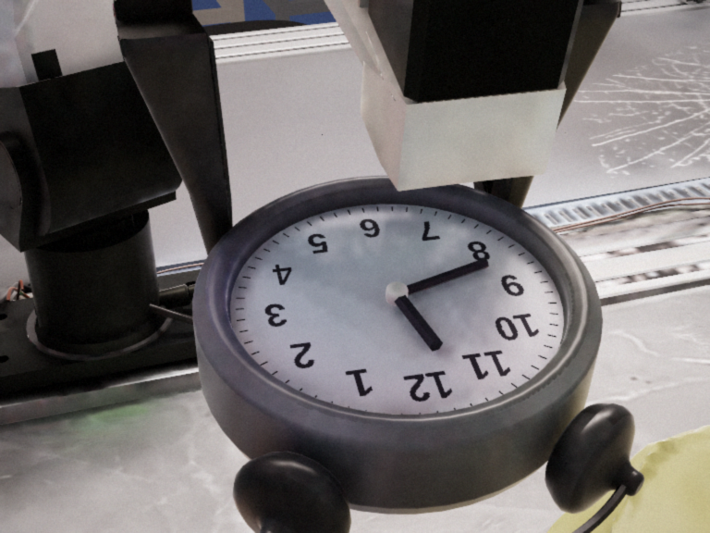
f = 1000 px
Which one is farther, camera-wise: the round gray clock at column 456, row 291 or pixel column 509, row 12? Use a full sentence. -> In this photo, of the round gray clock at column 456, row 291 and pixel column 509, row 12, the more distant one is the round gray clock at column 456, row 291.
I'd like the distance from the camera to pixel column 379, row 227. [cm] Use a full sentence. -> The camera is separated from pixel column 379, row 227 by 28.0 cm.
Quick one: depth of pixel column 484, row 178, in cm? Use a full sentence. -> Pixel column 484, row 178 lies at roughly 19.0 cm from the camera.
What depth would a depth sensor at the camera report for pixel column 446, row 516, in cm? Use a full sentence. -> The estimated depth of pixel column 446, row 516 from the camera is 42.4 cm.
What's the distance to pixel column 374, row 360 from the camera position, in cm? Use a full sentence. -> In this image, the depth of pixel column 374, row 360 is roughly 23.9 cm.
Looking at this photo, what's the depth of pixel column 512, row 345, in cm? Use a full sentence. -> Pixel column 512, row 345 appears at a camera distance of 24.4 cm.
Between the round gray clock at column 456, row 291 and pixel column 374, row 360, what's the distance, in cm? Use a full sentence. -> The direct distance between the round gray clock at column 456, row 291 and pixel column 374, row 360 works out to 3.4 cm.
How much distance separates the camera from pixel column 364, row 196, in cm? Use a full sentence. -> Pixel column 364, row 196 has a depth from the camera of 28.7 cm.
